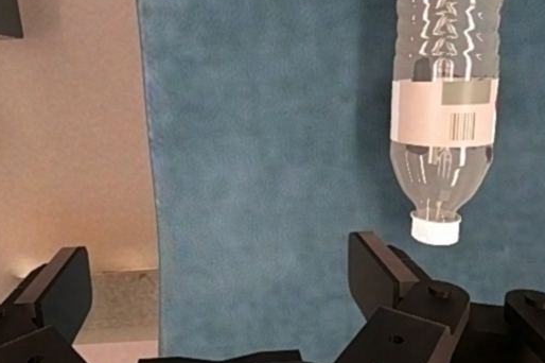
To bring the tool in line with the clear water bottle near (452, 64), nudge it right.
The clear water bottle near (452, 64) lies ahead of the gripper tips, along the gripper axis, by 12.6 centimetres.
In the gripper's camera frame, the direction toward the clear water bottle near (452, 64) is up.
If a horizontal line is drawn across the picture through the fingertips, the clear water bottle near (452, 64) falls above it.
